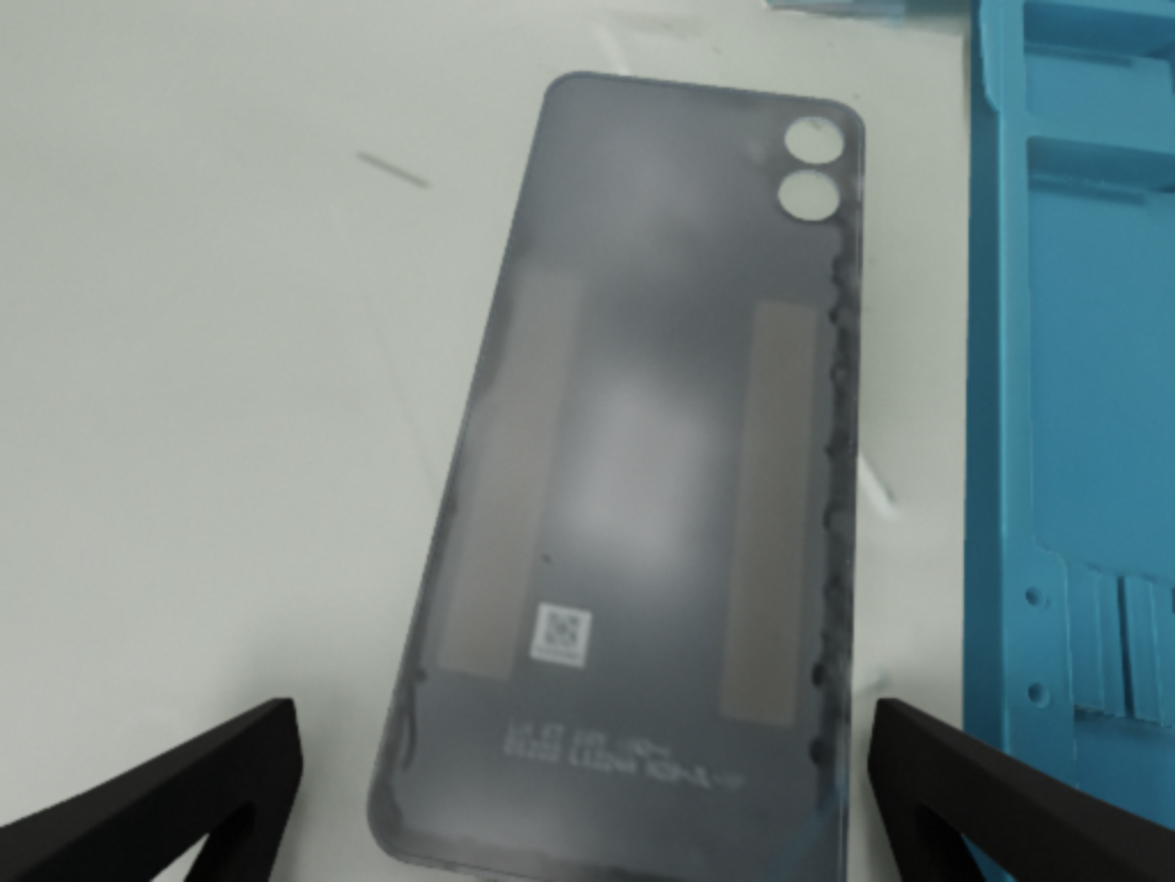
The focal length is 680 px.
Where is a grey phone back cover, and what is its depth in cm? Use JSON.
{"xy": [648, 240], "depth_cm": 14.6}
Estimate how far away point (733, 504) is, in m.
0.126
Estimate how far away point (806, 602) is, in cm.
12.0
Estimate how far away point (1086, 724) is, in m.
0.112
